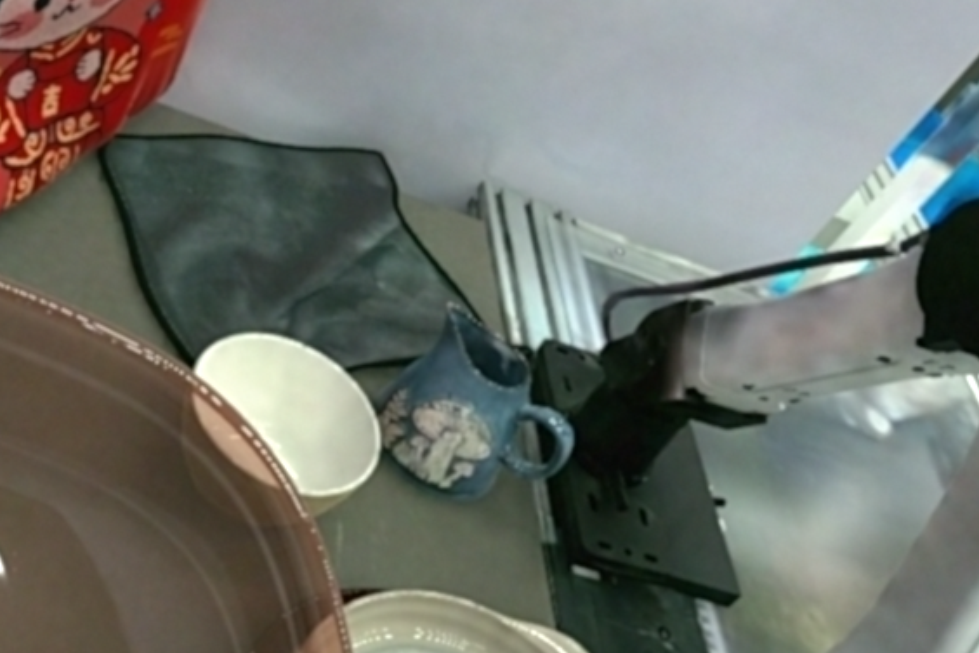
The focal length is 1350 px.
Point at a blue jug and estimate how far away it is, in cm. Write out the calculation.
Position in the image: (460, 407)
Edges: (405, 370), (542, 479)
Apparent size = √((542 − 405)² + (479 − 370)²) = 175 px
True size ≈ 11.3 cm
Distance from the camera = focal length × true size / apparent size = 1350 × 11.3 / 175 = 87.2 cm
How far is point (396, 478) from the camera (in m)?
0.876
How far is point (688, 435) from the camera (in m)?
1.018
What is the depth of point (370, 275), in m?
1.002
